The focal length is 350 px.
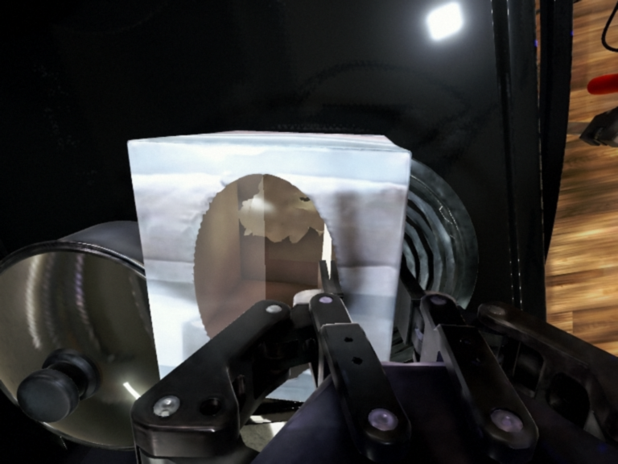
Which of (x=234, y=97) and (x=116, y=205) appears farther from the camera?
(x=116, y=205)

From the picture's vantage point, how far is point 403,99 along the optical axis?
0.972 ft

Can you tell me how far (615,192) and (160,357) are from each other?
1.453m

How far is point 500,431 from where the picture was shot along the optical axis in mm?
69

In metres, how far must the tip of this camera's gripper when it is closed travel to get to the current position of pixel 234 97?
0.215

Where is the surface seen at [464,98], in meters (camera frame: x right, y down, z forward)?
(0.128, -0.110, 0.291)

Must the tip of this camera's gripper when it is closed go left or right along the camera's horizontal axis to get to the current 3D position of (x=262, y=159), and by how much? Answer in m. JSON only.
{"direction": "left", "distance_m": 0.042}

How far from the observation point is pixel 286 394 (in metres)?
0.167

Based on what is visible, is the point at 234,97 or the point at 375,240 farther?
the point at 234,97

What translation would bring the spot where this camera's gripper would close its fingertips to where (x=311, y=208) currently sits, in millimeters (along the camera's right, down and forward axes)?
(-22, -38, 66)

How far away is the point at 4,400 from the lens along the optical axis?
0.388m

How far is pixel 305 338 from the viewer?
0.120 meters

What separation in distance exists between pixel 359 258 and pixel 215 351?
0.068 m

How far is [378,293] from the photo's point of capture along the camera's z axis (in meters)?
0.145

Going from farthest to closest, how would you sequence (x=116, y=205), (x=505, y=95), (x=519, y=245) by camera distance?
(x=116, y=205)
(x=519, y=245)
(x=505, y=95)

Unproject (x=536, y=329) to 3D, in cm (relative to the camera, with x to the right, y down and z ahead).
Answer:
(7.1, 3.0, 11.0)

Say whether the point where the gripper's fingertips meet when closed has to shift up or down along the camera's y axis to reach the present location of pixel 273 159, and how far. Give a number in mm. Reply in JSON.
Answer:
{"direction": "up", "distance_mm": 50}

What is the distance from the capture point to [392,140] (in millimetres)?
307

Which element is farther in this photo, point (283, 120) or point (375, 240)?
point (283, 120)

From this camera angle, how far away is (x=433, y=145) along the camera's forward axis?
12.01 inches

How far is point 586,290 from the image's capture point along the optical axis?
1.252m

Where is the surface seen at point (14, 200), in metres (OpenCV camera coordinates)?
(-0.301, -0.032, 0.360)

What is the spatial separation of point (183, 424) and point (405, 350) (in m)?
0.323

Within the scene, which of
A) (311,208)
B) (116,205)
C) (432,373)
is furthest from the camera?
(116,205)

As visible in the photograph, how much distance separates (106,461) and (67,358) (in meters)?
0.243

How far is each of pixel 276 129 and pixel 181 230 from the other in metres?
0.190
